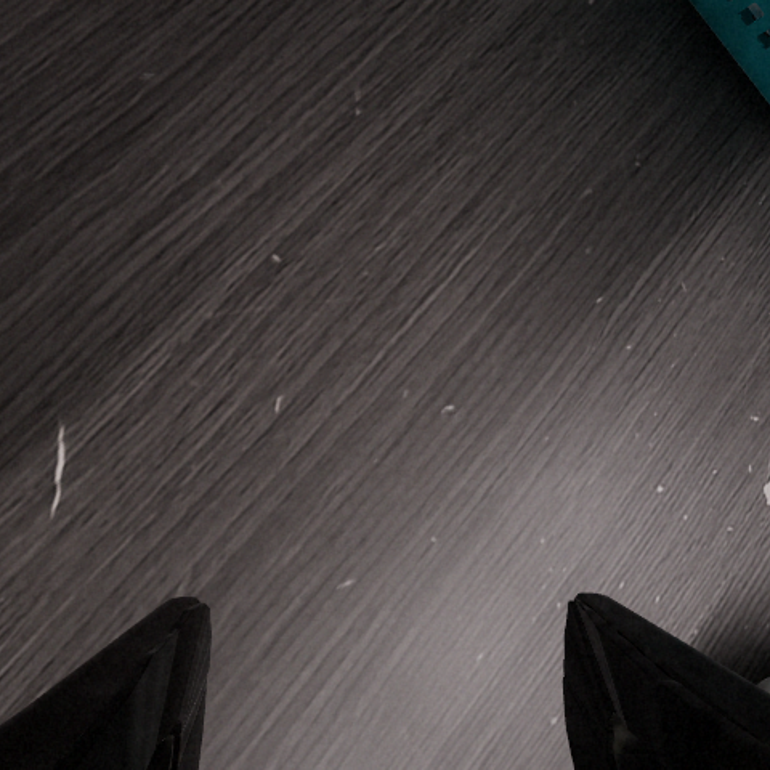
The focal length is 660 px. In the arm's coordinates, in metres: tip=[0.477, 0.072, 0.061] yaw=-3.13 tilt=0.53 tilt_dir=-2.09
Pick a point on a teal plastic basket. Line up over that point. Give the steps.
Teal plastic basket: at (735, 20)
Spot straight below the gripper: (260, 531)
Error right in the picture ~ 0.164 m
Error up in the picture ~ 0.174 m
Picture right, in the arm's axes = (cos(yaw), sin(yaw)) = (cos(-3.13), sin(-3.13)) = (-1.000, -0.012)
Picture up, in the arm's axes = (-sin(yaw), cos(yaw)) = (0.012, -1.000)
Move = error right * picture right + error up * picture up = 0.164 * (-1.000, -0.012) + 0.174 * (0.012, -1.000) = (-0.162, -0.176) m
New position = tip + move = (0.477, 0.072) + (-0.162, -0.176) = (0.315, -0.104) m
Distance to move = sqrt((-0.162)**2 + (-0.176)**2) = 0.239 m
Lined up before moving (within 0.02 m)? 0.239 >= 0.02, so no
